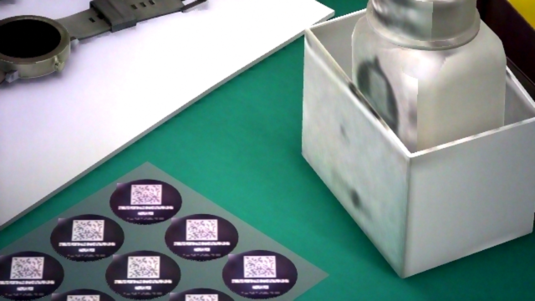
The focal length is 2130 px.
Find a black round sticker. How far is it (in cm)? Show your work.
Location: (138, 196)
Edges: (109, 201), (182, 201)
Size in pixels = 182 - 109 = 73 px
Real size: about 3.5 cm
Distance from the camera = focal length * real size / size in pixels = 2130 * 3.5 / 73 = 102.1 cm
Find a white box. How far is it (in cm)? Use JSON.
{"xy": [447, 192], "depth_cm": 98.4}
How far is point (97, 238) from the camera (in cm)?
101.9
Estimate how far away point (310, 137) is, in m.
1.06
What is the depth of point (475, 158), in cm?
98.0
